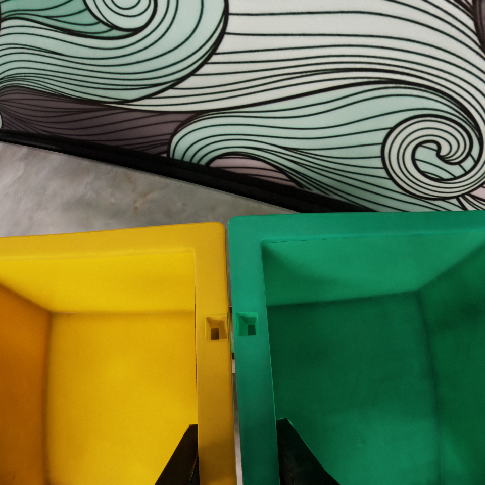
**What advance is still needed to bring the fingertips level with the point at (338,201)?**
26.0 cm

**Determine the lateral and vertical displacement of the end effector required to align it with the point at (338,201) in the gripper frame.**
12.5 cm right, 2.4 cm up

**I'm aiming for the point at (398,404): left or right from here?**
right

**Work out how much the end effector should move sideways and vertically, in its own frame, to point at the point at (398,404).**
8.7 cm right, 3.7 cm down

